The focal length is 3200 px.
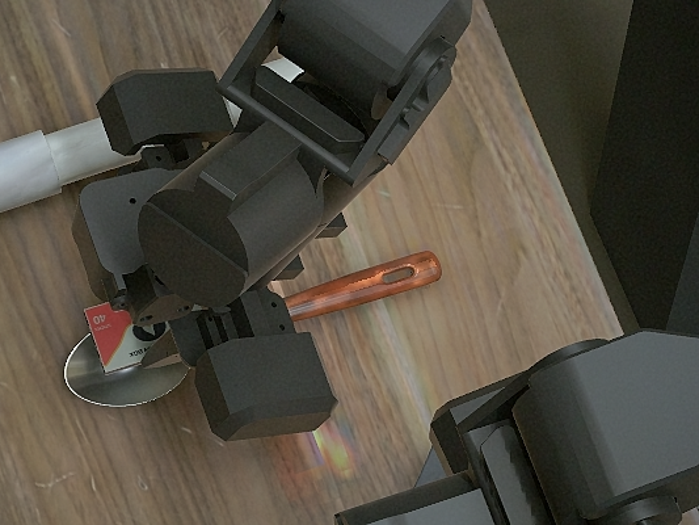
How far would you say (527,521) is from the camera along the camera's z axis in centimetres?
125.5

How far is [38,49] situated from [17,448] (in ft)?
0.729

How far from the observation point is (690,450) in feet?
3.969

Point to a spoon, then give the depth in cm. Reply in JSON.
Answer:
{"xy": [430, 272], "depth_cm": 162.2}

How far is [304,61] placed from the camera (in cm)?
138.4

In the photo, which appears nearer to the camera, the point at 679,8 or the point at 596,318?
the point at 596,318

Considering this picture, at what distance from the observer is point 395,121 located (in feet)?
4.504

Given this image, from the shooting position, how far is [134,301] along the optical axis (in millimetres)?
1437

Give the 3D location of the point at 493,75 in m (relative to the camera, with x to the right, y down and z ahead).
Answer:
(0.075, -0.098, 1.675)

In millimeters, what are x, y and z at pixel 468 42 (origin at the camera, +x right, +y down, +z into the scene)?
(63, -115, 1683)

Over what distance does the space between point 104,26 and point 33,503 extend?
266 mm

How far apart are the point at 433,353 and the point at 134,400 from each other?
152mm

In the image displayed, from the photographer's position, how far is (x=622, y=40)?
2667mm

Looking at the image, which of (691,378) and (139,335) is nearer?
(691,378)

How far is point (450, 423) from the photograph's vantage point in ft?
4.630

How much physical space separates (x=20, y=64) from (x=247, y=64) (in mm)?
306

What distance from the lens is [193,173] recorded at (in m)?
1.370

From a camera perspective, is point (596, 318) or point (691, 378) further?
point (596, 318)
